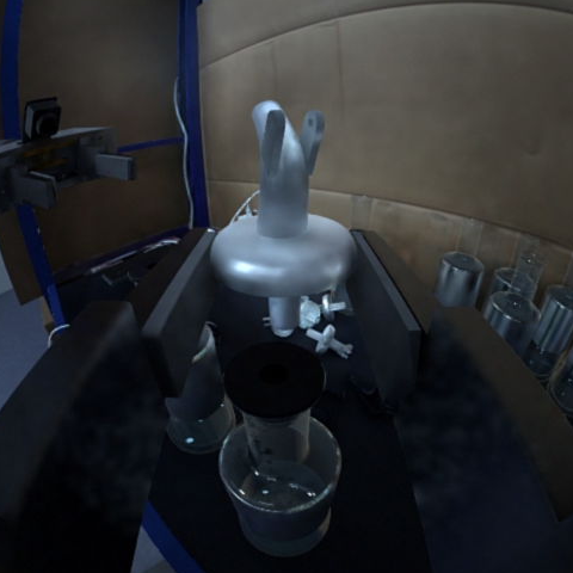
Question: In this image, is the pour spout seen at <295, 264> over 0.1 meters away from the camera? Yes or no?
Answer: no

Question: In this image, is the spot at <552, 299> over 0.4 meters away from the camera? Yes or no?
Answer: no

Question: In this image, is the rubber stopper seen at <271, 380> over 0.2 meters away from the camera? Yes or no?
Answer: no

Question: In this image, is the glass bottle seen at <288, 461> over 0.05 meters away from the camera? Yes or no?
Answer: yes

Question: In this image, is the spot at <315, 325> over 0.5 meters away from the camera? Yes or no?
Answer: no

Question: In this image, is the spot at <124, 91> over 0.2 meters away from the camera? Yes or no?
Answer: yes

